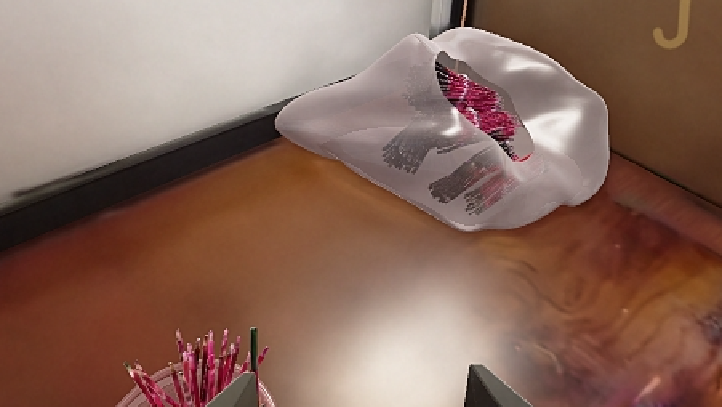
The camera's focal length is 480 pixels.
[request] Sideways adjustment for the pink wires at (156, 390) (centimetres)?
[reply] Left 7 cm.
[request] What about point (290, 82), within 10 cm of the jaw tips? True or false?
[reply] False.
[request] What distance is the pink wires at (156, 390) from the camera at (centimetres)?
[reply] ~17 cm.
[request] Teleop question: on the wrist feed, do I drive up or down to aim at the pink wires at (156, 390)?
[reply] Down.
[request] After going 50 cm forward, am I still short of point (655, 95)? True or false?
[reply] False.
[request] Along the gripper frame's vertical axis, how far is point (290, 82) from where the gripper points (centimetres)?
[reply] Up 2 cm.
